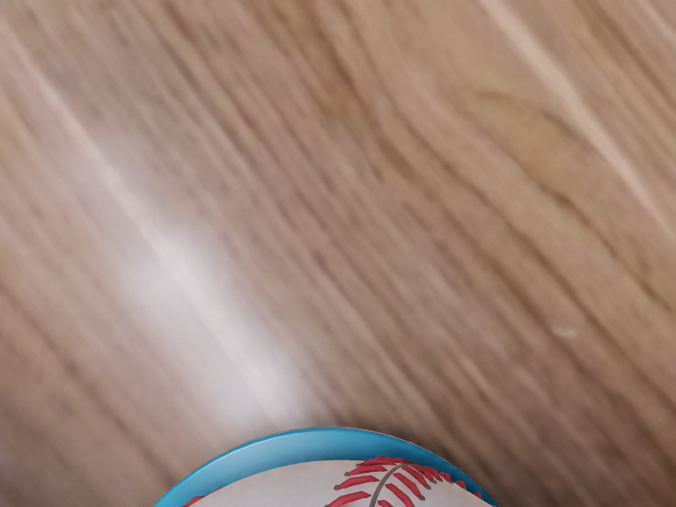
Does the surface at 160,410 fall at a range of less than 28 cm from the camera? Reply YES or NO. YES
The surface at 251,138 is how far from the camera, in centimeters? 14.4 cm.
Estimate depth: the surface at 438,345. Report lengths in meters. I'd say 0.138 m.
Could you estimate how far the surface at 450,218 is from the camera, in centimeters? Approximately 14.3 cm.
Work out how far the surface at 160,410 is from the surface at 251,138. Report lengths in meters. Straight line: 0.069 m.
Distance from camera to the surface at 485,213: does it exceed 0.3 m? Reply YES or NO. NO
